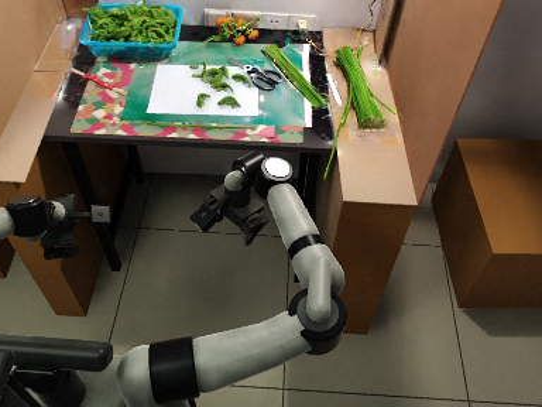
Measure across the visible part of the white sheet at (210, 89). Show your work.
Actual size ≈ 29.9 cm
Edges: (152, 88), (258, 91)
Size in the image = sqrt((258 - 152)^2 + (91 - 88)^2) = 106 px
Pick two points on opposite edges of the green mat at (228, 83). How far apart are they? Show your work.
Actual size ≈ 46.6 cm
Edges: (131, 80), (293, 85)
Size in the image = sqrt((293 - 131)^2 + (85 - 80)^2) = 162 px
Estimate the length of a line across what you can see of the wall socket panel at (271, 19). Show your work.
Actual size ≈ 25.6 cm
Edges: (234, 18), (314, 22)
Size in the image = sqrt((314 - 234)^2 + (22 - 18)^2) = 80 px
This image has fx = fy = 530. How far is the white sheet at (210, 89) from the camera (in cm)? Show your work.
Distance from the camera = focal length * actual size / size in the image = 530 * 29.9 / 106 = 149.5 cm
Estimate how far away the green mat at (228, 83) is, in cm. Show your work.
Distance from the camera = focal length * actual size / size in the image = 530 * 46.6 / 162 = 152.5 cm
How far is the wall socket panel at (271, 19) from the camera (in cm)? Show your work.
Distance from the camera = focal length * actual size / size in the image = 530 * 25.6 / 80 = 169.6 cm
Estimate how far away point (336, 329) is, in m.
0.781
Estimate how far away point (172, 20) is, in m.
1.630
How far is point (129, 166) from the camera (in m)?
2.090
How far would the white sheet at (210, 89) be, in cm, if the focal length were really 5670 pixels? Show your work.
Distance from the camera = focal length * actual size / size in the image = 5670 * 29.9 / 106 = 1599.4 cm
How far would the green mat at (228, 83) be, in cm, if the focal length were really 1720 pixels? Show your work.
Distance from the camera = focal length * actual size / size in the image = 1720 * 46.6 / 162 = 494.8 cm
